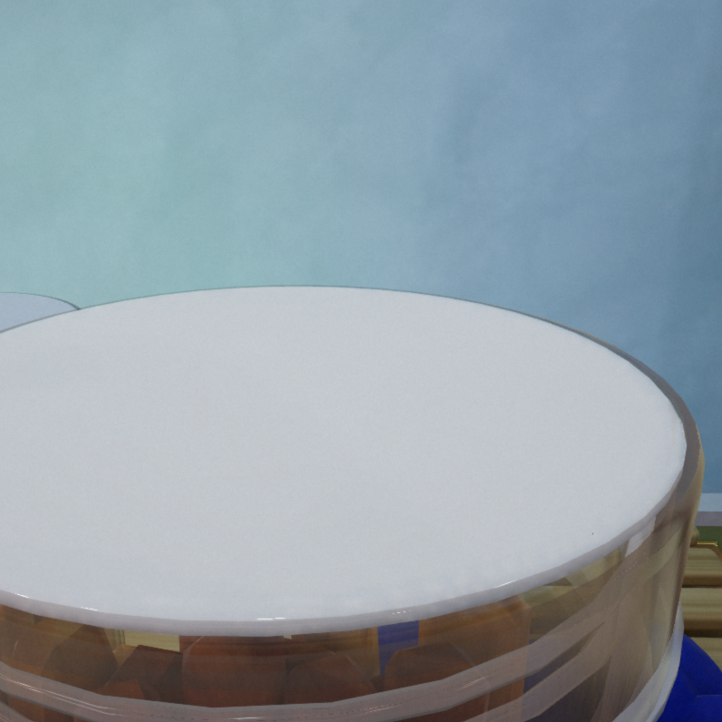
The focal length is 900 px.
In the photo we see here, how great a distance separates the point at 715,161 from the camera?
0.49m

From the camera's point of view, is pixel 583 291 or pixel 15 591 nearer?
pixel 15 591

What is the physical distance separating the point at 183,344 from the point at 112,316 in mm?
10

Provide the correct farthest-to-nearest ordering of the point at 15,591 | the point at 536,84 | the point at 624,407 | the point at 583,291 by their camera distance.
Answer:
the point at 583,291 → the point at 536,84 → the point at 624,407 → the point at 15,591

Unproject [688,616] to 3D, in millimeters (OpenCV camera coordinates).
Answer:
(151, 119, 420)

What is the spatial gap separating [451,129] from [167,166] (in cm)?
15.0

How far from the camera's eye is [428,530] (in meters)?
0.04

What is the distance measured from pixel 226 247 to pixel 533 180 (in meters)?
0.17

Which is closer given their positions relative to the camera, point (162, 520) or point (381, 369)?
point (162, 520)

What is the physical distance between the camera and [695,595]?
435 mm

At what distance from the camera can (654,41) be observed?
1.537ft

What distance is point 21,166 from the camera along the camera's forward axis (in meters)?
0.48

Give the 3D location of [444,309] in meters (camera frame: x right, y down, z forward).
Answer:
(0.007, -0.004, 0.078)

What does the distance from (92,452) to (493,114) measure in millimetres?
453

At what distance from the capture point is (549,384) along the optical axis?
6.2 cm

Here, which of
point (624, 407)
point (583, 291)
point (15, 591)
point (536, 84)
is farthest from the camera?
point (583, 291)

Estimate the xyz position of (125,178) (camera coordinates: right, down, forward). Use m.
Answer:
(-0.127, -0.098, 0.484)

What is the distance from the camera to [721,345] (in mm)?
524

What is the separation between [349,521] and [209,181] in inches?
18.14

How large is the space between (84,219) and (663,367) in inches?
13.22

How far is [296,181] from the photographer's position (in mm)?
487

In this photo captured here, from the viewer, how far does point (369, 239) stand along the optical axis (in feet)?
1.64
